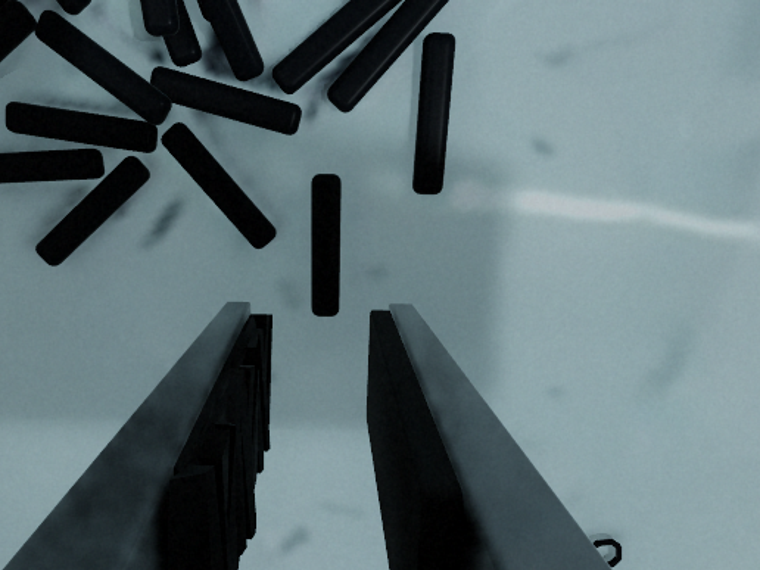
the 3d offset from hand to the black rod at (324,209) in hand frame
Roughly is fine.
right 0 cm, then up 2 cm, then forward 1 cm
what's the in-plane offset to the point at (102,136) from the tool tip's line
Roughly is fine.
left 4 cm, then up 4 cm
gripper pushed 3.2 cm where it points... still short of the point at (74,139)?
no
sideways offset the point at (61,30) vs gripper
Roughly is fine.
left 4 cm
depth from camera for the point at (102,136)
Roughly is fine.
9 cm
Move the jaws to point at the point at (74,139): how far each way? Roughly is fine.
left 4 cm, then up 4 cm
Relative to the claw's center line in the wrist camera, how far up or down is the point at (61,30)? Roughly is fine.
up 5 cm
